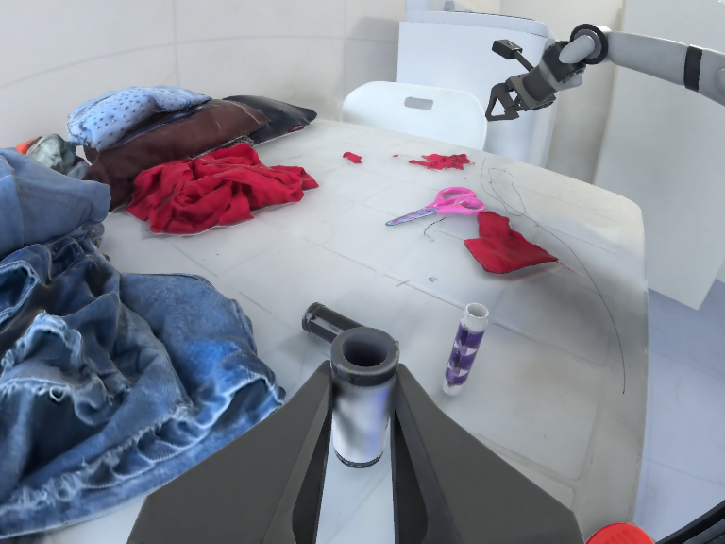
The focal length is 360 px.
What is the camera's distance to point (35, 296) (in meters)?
0.116

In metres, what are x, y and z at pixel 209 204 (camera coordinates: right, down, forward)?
(-0.155, -0.068, 0.335)

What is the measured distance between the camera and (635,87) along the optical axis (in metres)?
1.127

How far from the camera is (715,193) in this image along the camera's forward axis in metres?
1.060

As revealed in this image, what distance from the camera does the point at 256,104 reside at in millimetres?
629

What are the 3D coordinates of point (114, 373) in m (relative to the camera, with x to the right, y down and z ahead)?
(-0.111, 0.046, 0.130)

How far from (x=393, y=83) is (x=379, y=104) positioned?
0.072m

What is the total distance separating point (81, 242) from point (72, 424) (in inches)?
6.09

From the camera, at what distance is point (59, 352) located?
106 mm

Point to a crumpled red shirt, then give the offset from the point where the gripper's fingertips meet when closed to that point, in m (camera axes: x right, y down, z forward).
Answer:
(229, 176), offset (-0.144, -0.137, 0.247)

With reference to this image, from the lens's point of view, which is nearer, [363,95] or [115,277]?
[115,277]

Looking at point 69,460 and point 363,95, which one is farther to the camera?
point 363,95

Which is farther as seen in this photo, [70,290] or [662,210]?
[662,210]

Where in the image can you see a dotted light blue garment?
(111, 109)

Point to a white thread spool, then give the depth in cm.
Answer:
[355, 404], 9.9 cm

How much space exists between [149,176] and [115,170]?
0.051m

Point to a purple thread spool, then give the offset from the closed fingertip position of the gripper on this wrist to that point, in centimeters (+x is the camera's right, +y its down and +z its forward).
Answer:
[475,328], offset (5.1, -0.8, 4.4)

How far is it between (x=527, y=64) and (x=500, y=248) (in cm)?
41.8

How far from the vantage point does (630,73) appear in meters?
1.113

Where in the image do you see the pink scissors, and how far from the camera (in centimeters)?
[462,198], 38.6 centimeters

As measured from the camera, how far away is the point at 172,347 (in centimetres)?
16.2

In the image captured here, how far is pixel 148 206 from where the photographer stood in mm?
352
